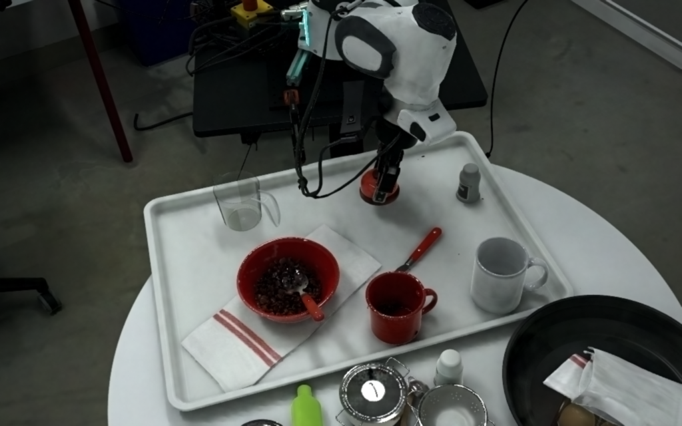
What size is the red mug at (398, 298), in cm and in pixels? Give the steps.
Real span ≈ 11.2 cm
Endpoints: (375, 336), (413, 276)
Apparent span = √((413 − 375)² + (336 − 276)²) = 71 px
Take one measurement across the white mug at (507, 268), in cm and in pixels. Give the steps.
Real span ≈ 12.2 cm
Endpoints: (479, 308), (524, 247)
Apparent span = √((524 − 479)² + (308 − 247)²) = 76 px
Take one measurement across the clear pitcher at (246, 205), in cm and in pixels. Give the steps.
Real span ≈ 10.7 cm
Endpoints: (242, 170), (250, 229)
Apparent span = √((250 − 242)² + (229 − 170)²) = 60 px
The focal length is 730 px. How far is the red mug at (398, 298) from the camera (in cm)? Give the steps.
Distance from the camera = focal length × real span ÷ apparent span = 730 × 11.2 ÷ 71 = 115.2 cm
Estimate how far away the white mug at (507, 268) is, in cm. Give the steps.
Distance from the camera = focal length × real span ÷ apparent span = 730 × 12.2 ÷ 76 = 117.2 cm
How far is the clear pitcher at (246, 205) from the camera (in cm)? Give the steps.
Distance from the camera = focal length × real span ÷ apparent span = 730 × 10.7 ÷ 60 = 130.2 cm
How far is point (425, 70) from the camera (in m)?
1.063
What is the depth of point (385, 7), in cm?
108.2
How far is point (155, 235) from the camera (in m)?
1.289
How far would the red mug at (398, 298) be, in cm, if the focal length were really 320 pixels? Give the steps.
Distance from the camera = focal length × real span ÷ apparent span = 320 × 11.2 ÷ 71 = 50.5 cm
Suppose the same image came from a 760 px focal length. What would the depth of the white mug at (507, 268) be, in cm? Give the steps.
Distance from the camera = focal length × real span ÷ apparent span = 760 × 12.2 ÷ 76 = 122.0 cm
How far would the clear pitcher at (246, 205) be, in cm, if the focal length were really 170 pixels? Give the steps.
Distance from the camera = focal length × real span ÷ apparent span = 170 × 10.7 ÷ 60 = 30.3 cm
